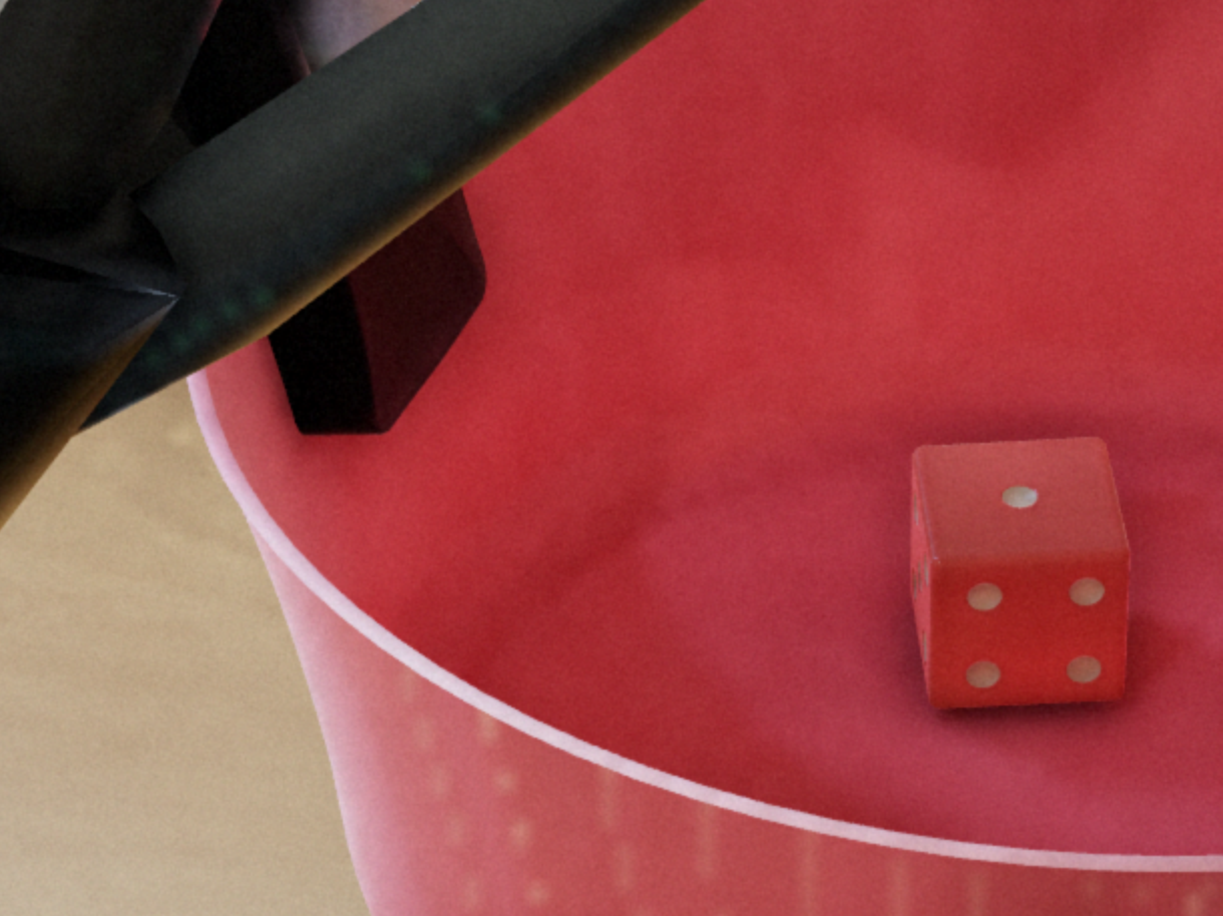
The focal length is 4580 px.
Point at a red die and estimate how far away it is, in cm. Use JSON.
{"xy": [997, 544], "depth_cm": 33.0}
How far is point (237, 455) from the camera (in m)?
0.309
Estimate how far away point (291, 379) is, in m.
0.324
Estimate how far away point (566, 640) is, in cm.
34.9
